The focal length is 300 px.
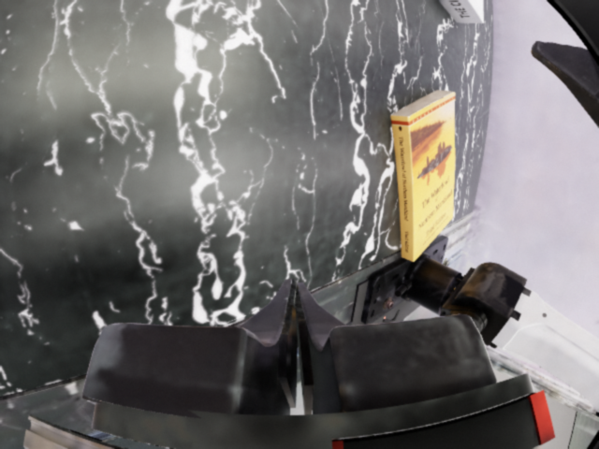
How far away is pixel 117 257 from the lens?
140 mm

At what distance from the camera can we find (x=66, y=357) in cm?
12.9

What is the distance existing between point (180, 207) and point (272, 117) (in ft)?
0.255

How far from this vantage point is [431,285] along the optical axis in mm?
333

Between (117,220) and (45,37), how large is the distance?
3.94 inches

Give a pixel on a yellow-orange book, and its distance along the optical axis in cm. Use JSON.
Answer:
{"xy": [418, 128], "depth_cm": 25.3}

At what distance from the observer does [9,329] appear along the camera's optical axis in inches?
4.00

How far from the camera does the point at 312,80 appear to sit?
185 millimetres

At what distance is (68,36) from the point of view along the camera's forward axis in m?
0.087

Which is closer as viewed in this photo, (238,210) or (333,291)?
(238,210)

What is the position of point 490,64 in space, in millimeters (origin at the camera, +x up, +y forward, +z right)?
(286, 403, 342)

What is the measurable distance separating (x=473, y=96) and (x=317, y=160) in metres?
0.335

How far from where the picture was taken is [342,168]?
0.232 m

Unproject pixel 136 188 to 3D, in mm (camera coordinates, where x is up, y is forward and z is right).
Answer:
(18, 137, -84)

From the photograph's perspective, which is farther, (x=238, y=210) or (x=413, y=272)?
(x=413, y=272)

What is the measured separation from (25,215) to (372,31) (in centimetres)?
26.5

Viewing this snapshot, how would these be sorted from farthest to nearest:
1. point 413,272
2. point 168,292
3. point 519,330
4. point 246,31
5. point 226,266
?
1. point 413,272
2. point 519,330
3. point 226,266
4. point 168,292
5. point 246,31

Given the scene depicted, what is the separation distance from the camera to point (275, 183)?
195mm
